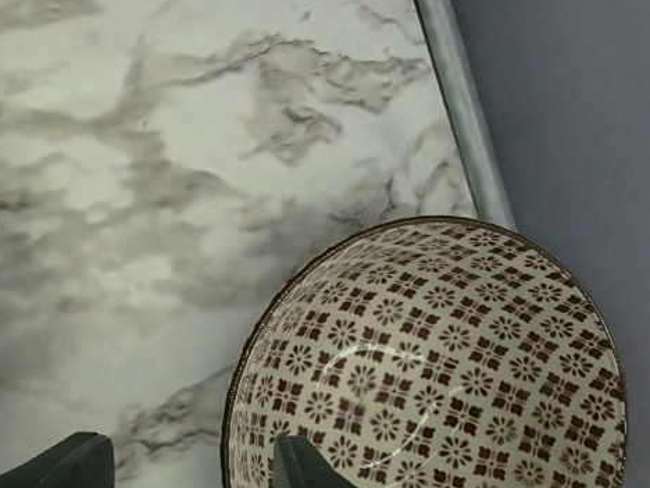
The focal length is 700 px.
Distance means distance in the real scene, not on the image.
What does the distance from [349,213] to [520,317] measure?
0.212ft

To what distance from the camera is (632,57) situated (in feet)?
0.791

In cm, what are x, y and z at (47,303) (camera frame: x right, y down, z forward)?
(-8.4, 1.8, 20.8)

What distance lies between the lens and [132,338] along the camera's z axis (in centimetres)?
21.6

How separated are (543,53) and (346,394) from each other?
15.0 centimetres

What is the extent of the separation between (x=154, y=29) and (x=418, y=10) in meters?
0.107

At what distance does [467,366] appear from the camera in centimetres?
23.8

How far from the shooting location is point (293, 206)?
236 mm

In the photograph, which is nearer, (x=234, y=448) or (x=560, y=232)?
(x=234, y=448)

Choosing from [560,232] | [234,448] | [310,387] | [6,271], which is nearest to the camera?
[234,448]

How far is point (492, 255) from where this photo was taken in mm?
202

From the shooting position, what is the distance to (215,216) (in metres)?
0.226

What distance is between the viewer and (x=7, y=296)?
0.668 feet

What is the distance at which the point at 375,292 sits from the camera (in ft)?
0.742

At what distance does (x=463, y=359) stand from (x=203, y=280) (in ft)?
0.293

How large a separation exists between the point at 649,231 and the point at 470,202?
6.2 cm

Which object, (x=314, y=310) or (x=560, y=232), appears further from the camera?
(x=560, y=232)

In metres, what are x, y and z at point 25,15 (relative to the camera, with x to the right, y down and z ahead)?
(-0.091, -0.070, 0.207)

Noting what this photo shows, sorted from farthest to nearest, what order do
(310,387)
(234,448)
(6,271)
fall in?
(310,387), (6,271), (234,448)

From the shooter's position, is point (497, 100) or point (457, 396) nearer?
point (457, 396)

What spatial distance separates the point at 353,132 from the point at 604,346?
103 millimetres

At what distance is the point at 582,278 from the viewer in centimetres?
29.5

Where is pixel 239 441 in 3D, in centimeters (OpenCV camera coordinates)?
(-2.3, 5.2, 18.6)
